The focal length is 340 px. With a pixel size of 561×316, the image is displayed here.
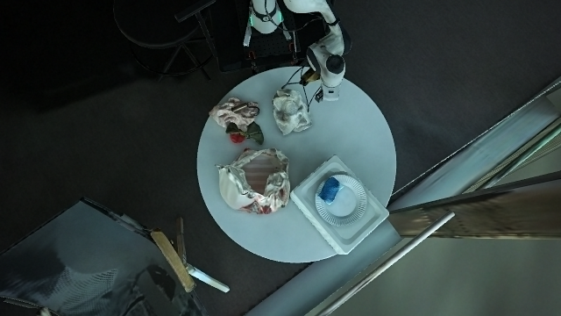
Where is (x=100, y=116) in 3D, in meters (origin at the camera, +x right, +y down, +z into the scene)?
(-1.371, -0.317, 2.563)

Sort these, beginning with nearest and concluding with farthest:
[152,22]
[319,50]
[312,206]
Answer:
[319,50] → [312,206] → [152,22]

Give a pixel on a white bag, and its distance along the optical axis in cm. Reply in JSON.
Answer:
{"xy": [260, 183], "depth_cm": 166.6}

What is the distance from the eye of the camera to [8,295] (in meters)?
1.558

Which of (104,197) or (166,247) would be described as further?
(104,197)

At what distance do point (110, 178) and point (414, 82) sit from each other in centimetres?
238.2

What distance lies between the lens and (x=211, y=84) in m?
2.604

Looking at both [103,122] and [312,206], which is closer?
[312,206]

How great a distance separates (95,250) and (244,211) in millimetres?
819

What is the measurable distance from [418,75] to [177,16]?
6.393ft

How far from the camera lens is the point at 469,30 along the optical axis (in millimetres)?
2666

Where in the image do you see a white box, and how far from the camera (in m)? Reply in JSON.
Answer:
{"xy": [341, 245], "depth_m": 1.438}

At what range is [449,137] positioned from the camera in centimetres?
247.4

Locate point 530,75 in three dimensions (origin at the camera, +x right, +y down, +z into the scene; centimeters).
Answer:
(191.0, -63.2, 257.1)

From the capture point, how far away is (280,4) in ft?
6.137

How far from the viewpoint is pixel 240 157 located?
1.667m

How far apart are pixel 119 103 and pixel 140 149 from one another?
0.418 meters

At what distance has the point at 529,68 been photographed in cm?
258.3

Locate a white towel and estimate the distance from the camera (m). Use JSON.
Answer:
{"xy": [294, 119], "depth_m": 1.662}

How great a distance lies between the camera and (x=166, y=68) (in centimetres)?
256.9

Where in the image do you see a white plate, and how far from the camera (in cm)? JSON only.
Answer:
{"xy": [345, 199], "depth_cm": 148.5}
